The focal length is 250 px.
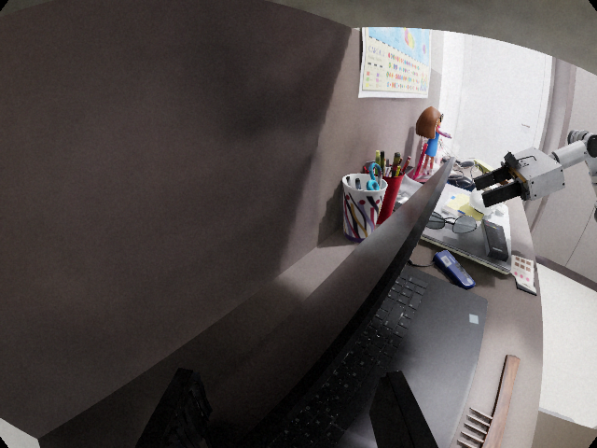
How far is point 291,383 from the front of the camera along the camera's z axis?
7.1 cm

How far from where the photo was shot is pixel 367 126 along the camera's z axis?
1.586 ft

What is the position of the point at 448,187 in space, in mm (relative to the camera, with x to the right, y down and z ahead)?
(472, -116, 694)

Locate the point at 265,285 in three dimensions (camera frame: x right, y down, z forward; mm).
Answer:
(-54, 99, 398)

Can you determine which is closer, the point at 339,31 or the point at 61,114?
the point at 61,114

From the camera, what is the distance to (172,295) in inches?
10.19

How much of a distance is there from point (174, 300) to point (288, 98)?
11.19 inches

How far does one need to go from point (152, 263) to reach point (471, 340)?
41.5cm

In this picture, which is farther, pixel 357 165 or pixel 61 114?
pixel 357 165

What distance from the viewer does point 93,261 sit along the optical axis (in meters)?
0.174

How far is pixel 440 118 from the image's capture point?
0.643 metres

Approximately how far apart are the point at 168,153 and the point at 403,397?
242 mm

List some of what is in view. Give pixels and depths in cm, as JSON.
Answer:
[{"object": "sunglasses", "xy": [467, 224], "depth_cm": 46.0}, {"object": "wooden comb", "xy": [502, 412], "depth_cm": 17.5}, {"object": "brown haired doll", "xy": [429, 130], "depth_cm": 66.1}]

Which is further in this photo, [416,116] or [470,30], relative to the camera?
[416,116]

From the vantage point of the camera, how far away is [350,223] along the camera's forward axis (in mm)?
476

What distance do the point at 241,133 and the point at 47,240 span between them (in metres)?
0.222

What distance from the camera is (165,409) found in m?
0.062

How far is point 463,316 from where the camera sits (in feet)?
1.009
